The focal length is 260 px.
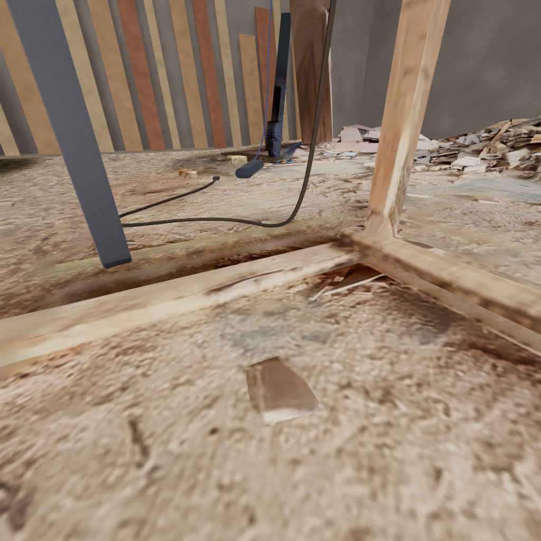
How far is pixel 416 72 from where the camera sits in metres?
0.291

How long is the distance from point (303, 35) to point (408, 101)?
190.3cm

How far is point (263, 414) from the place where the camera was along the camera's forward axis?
18.2 centimetres

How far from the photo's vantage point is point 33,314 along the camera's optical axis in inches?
10.72

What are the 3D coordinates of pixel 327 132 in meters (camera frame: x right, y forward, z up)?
(0.406, 1.818, 0.974)

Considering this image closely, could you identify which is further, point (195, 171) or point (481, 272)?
point (195, 171)

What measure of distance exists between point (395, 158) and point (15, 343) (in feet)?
1.520

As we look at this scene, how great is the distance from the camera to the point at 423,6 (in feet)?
0.885

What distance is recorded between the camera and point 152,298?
29.7 centimetres

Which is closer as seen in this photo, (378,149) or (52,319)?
(52,319)

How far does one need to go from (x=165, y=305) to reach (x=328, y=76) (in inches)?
74.55

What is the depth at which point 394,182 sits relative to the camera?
34.7 centimetres

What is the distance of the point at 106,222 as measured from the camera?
38.9 cm

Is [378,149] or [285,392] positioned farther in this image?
[378,149]

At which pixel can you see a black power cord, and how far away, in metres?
(329,30), 0.344 metres

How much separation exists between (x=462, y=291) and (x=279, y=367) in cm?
22.2

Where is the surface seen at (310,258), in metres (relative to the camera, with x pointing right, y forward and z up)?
(0.061, 0.386, 0.019)

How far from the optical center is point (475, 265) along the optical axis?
0.309 m

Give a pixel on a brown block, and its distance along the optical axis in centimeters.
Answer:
(285, 388), 19.9 centimeters
